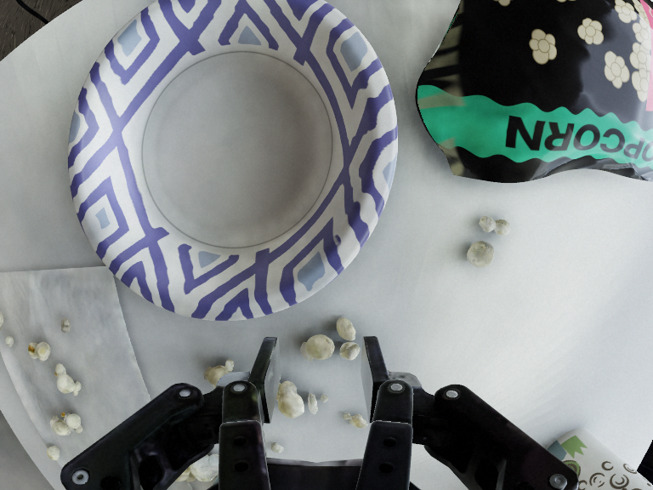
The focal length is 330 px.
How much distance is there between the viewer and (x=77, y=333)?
17.1 cm

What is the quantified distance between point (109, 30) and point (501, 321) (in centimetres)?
29.0

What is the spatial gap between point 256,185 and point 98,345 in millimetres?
154

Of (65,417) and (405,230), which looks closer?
(405,230)

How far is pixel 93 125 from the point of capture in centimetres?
11.8

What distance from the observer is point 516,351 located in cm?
16.9

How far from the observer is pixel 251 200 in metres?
0.153

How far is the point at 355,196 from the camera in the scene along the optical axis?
0.120m

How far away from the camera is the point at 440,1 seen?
13.1cm

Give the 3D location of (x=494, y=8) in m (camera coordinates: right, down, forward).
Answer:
(0.070, -0.099, 0.098)

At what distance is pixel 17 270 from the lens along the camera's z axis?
16.6cm

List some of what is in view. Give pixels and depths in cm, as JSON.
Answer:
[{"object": "blue patterned bowl", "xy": [209, 118], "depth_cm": 14.5}, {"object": "popcorn", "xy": [313, 349], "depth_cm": 15.6}]

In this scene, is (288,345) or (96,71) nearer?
(96,71)

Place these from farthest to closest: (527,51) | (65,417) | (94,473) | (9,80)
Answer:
(65,417)
(9,80)
(527,51)
(94,473)

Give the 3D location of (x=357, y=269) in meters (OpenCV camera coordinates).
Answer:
(0.015, 0.012, 0.160)

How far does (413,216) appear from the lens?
155mm

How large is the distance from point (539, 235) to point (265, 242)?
0.148 metres

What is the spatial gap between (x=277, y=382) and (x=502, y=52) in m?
0.172
